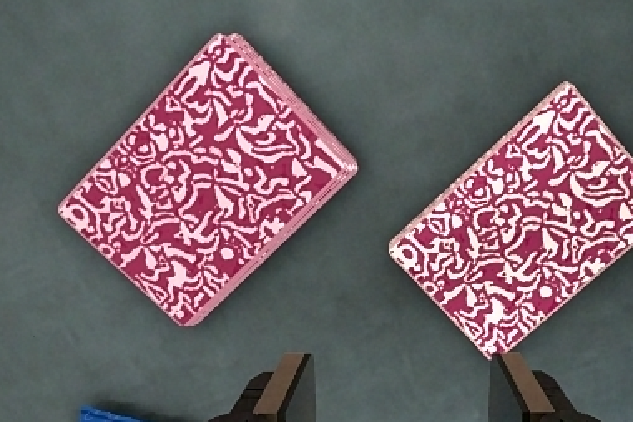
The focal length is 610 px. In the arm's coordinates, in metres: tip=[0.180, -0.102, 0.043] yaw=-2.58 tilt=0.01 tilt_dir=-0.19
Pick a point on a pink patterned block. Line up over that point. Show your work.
Pink patterned block: at (509, 236)
Going straight down, the gripper lands at: (401, 301)
Gap right in the picture ≈ 0.040 m
Gap up in the picture ≈ 0.027 m
Picture right, in the arm's axes = (cos(yaw), sin(yaw)) = (cos(-2.58), sin(-2.58)) = (-0.846, -0.533)
Picture up, in the arm's axes = (-sin(yaw), cos(yaw)) = (0.533, -0.846)
Move = gap right · picture right + gap up · picture up = 0.040 · (-0.846, -0.533) + 0.027 · (0.533, -0.846) = (-0.019, -0.044) m
Target = tip + move = (0.180, -0.102) + (-0.019, -0.044) = (0.161, -0.146) m
Length of the move = √((-0.019)² + (-0.044)²) = 0.048 m
Lined up already (within 0.02 m)? 0.048 ≥ 0.02, so no
